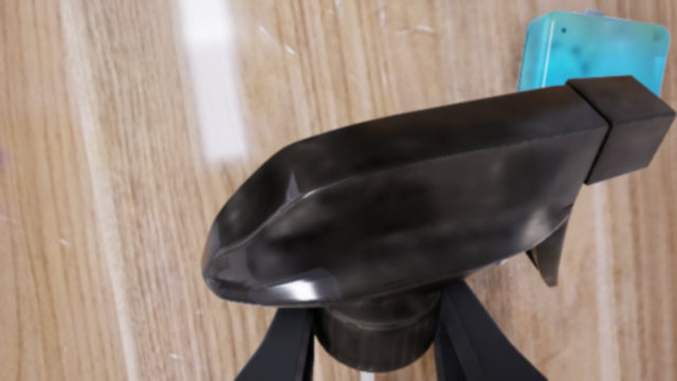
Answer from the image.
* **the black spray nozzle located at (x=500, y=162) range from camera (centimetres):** 9
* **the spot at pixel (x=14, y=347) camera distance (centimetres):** 29
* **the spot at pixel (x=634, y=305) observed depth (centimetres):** 31
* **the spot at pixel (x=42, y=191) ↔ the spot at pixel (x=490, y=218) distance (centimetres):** 26
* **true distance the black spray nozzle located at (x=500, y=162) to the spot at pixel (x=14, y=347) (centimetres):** 31
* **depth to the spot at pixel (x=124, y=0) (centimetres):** 27
